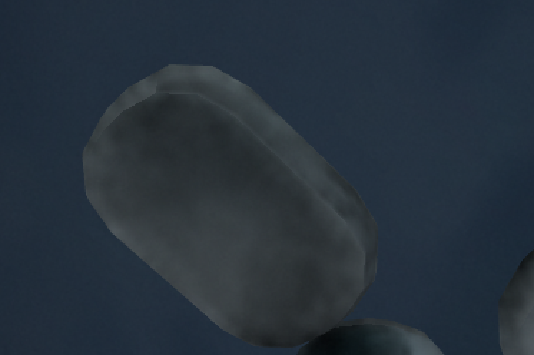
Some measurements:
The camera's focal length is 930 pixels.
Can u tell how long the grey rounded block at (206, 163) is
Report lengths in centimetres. 3.2 centimetres
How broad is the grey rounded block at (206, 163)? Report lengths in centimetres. 2.0 centimetres
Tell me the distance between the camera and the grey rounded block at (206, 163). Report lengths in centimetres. 8.9 centimetres
